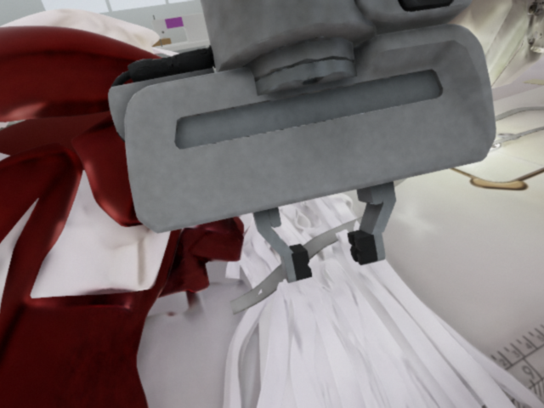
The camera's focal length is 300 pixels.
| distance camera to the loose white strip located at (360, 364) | 15.8 centimetres |
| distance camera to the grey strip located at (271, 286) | 21.2 centimetres |
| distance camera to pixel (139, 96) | 14.6 centimetres |
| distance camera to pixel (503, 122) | 44.0 centimetres |
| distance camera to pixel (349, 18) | 13.3 centimetres |
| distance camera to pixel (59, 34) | 16.9 centimetres |
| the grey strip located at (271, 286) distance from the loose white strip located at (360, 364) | 7.5 centimetres |
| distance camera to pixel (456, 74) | 16.3 centimetres |
